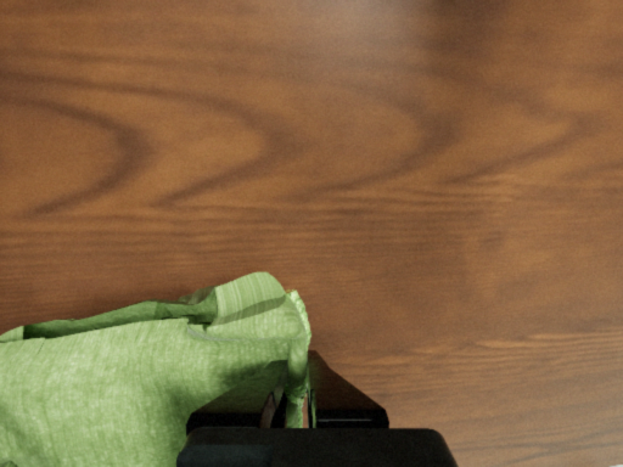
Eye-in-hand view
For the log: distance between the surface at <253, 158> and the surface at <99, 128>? Around 95 mm, point to point.
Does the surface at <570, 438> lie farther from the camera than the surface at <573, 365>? yep
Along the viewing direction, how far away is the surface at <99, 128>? It's 177 mm away.
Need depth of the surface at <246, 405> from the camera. Looks like 86 mm.
